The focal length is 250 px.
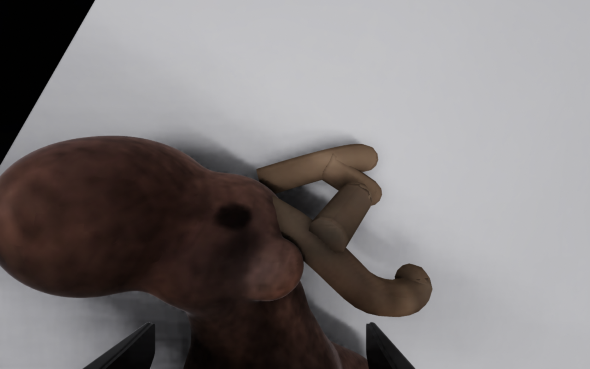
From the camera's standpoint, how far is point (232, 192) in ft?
0.240

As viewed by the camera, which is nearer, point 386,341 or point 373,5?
point 386,341

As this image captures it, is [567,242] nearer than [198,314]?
No

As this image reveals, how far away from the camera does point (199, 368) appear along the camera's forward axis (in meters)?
0.082

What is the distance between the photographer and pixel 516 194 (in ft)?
0.479

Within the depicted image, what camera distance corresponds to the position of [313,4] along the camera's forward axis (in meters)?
0.110

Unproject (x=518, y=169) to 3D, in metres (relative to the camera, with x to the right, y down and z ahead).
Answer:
(0.129, -0.009, 0.143)

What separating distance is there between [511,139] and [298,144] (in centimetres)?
12.1

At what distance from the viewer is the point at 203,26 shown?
10.5 centimetres

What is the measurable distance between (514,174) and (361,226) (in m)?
0.096

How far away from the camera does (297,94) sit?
0.116 metres

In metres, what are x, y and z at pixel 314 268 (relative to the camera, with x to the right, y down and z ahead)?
(0.006, 0.025, 0.073)

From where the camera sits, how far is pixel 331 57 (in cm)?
11.5

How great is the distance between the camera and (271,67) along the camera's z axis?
4.40 inches

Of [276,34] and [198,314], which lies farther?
[276,34]

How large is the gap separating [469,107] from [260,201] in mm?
126

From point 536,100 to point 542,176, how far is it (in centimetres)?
4.5
